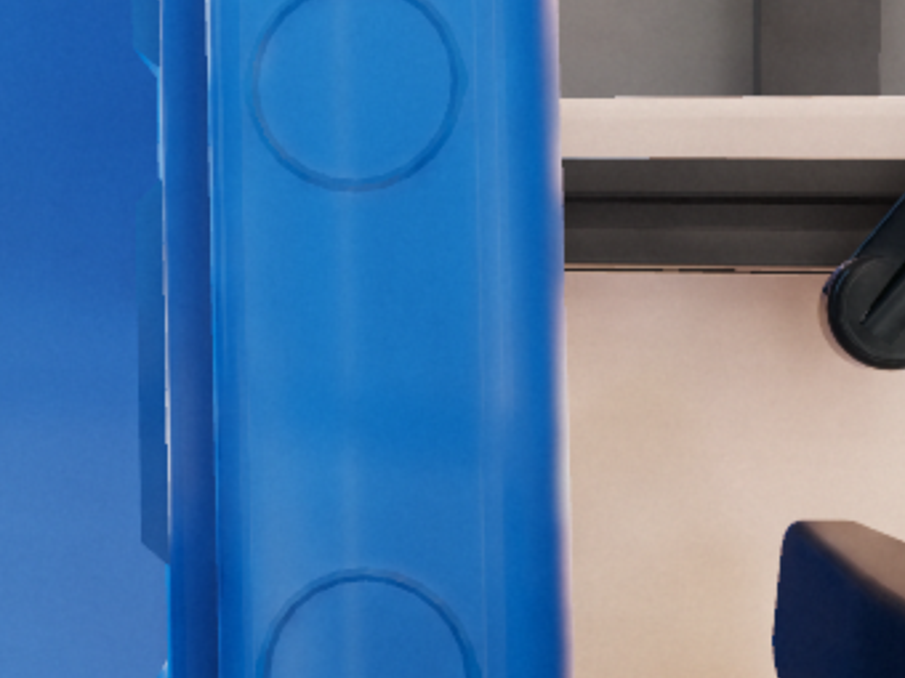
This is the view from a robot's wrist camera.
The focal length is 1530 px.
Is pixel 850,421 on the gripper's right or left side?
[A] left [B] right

[B] right

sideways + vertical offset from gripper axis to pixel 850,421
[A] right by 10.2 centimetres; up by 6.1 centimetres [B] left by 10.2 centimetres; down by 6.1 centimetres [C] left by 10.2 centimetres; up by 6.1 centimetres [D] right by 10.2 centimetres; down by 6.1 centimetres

[D] right by 10.2 centimetres; down by 6.1 centimetres

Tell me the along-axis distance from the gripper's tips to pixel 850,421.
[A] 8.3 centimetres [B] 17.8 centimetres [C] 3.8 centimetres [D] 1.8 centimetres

[B] 17.8 centimetres

